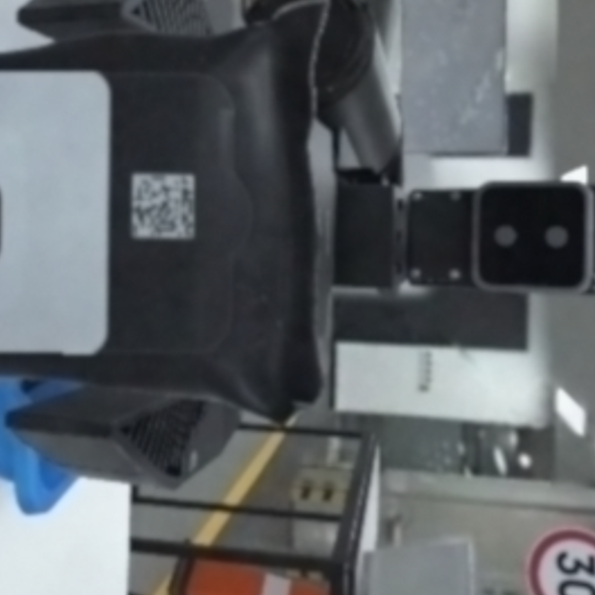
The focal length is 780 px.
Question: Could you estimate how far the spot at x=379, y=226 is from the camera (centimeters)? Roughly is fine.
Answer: 31 cm

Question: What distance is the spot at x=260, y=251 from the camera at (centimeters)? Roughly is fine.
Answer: 15 cm

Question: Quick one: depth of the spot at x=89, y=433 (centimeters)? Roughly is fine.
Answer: 16 cm

